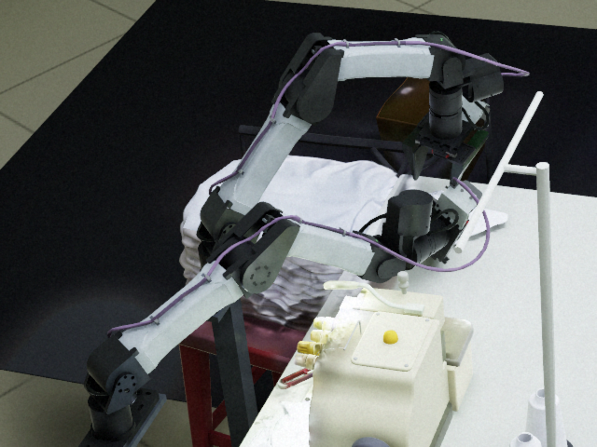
Q: Estimate the camera's range to the cream overlock sewing machine at pixel <350, 388>.
[a] 2.6 meters
[b] 1.7 meters
[c] 1.2 meters
A: [a] 2.6 meters
Q: Estimate the camera's range to the red thread snips at pixel <285, 385>.
[a] 2.8 meters
[b] 1.5 meters
[c] 0.8 meters
[d] 0.4 meters
A: [a] 2.8 meters
Q: Estimate the camera's range to pixel <331, 393>.
[a] 1.4 meters
[b] 2.6 meters
A: [b] 2.6 meters
Q: Estimate the camera's range to pixel <340, 153>.
[a] 4.8 meters
[b] 10.2 meters
[c] 21.6 meters
A: [a] 4.8 meters
